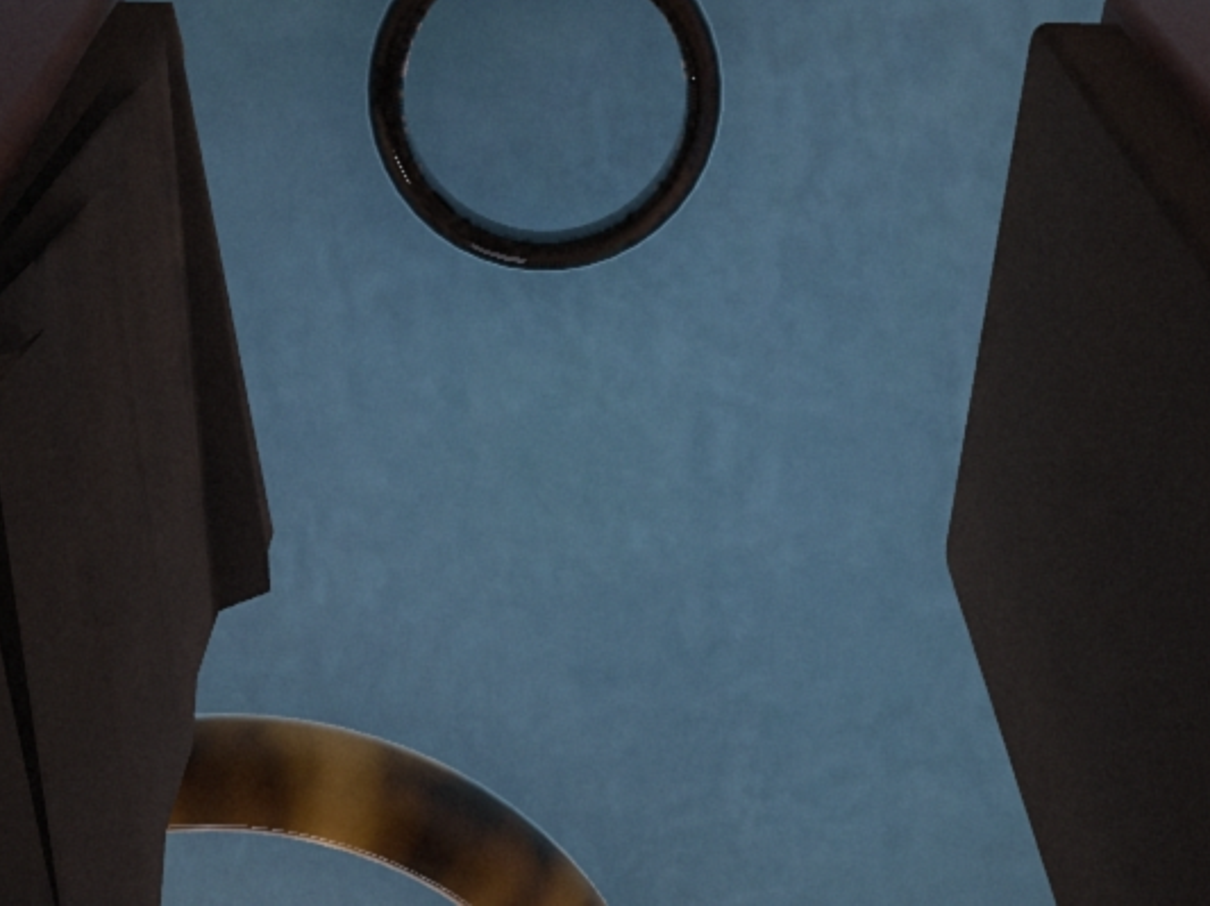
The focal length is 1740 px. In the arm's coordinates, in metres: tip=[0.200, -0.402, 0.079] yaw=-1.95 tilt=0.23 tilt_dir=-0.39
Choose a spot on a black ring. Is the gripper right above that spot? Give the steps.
Black ring: pixel (625, 228)
Where the gripper would land: (581, 133)
Offset right in the picture ≈ 0.003 m
Offset up in the picture ≈ -0.005 m
Picture right, in the arm's axes = (cos(yaw), sin(yaw)) = (cos(-1.95), sin(-1.95)) = (-0.370, -0.929)
Picture up, in the arm's axes = (-sin(yaw), cos(yaw)) = (0.929, -0.370)
Move = offset right × picture right + offset up × picture up = 0.003 × (-0.370, -0.929) + (-0.005) × (0.929, -0.370) = (-0.006, -0.001) m
New position = tip + move = (0.200, -0.402) + (-0.006, -0.001) = (0.194, -0.403) m
Distance to move = √((-0.006)² + (-0.001)²) = 0.006 m
Lined up (within 0.02 m)? 0.006 < 0.02, so yes
